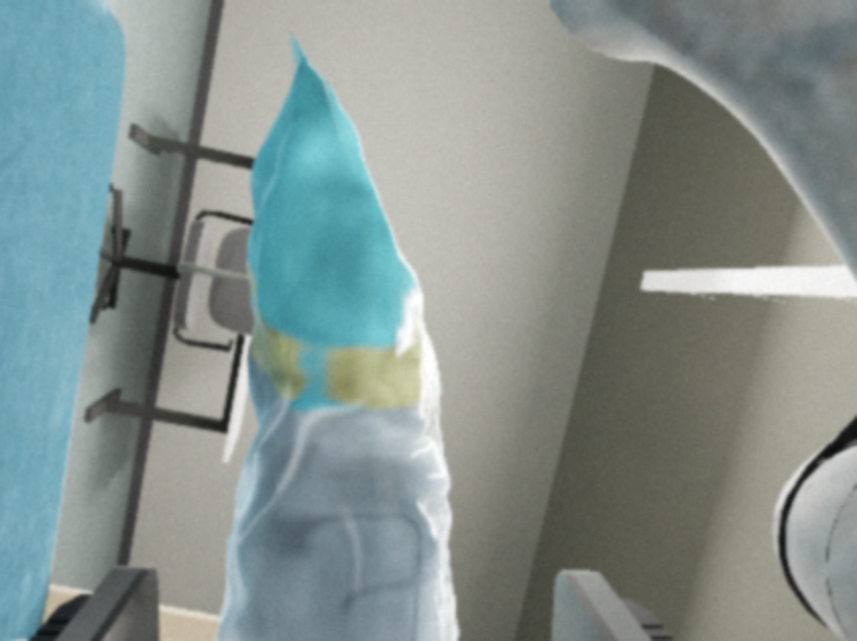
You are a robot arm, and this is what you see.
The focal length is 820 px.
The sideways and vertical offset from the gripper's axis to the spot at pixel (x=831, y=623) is 20.5 centimetres right and 9.2 centimetres down.
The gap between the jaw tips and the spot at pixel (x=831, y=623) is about 29.3 centimetres.
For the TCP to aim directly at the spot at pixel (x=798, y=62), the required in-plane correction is 17.1 centimetres right and 13.9 centimetres up.
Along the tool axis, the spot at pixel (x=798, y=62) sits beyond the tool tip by 18.8 centimetres.
